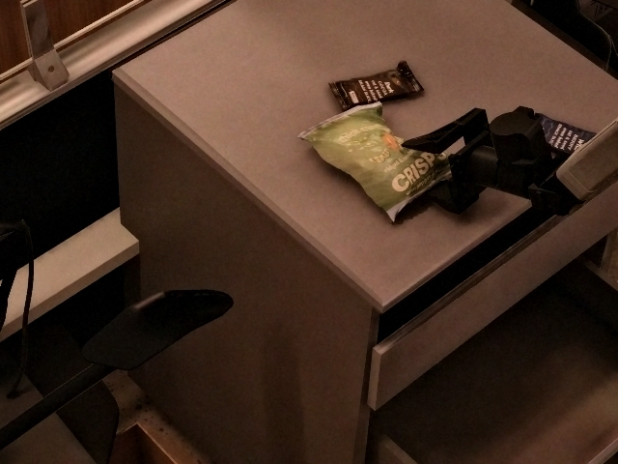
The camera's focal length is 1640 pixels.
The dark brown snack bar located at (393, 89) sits 2.58 m from the camera.
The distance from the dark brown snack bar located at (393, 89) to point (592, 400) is 0.66 m.
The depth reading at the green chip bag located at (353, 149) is 2.44 m.
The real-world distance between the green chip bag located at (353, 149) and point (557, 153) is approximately 0.32 m.
